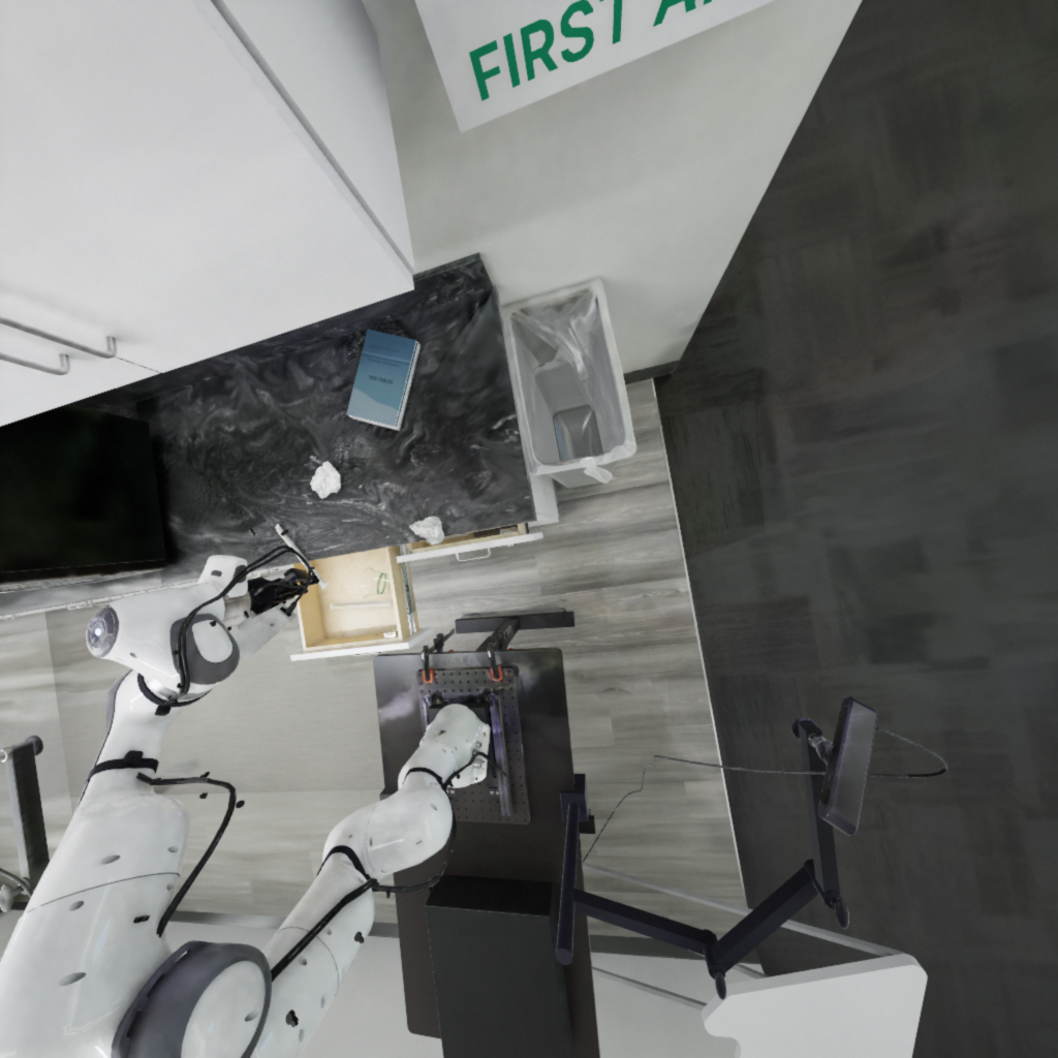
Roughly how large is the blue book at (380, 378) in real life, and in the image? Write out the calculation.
Real size ≈ 23.0 cm
Opposite edges: (370, 420), (392, 334)
Size in pixels = √((392 - 370)² + (420 - 334)²) = 89 px
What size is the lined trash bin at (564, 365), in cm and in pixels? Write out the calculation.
Real size ≈ 48.6 cm
Opposite edges: (546, 304), (586, 474)
Size in pixels = √((586 - 546)² + (474 - 304)²) = 175 px
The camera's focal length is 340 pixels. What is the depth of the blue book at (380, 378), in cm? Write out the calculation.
Distance = focal length · real size / size in pixels = 340 · 23.0 / 89 = 87.9 cm
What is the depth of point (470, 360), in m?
0.886
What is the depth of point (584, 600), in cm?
169.2
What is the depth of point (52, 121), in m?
0.227
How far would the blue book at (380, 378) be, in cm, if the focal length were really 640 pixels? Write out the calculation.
Distance = focal length · real size / size in pixels = 640 · 23.0 / 89 = 165.4 cm
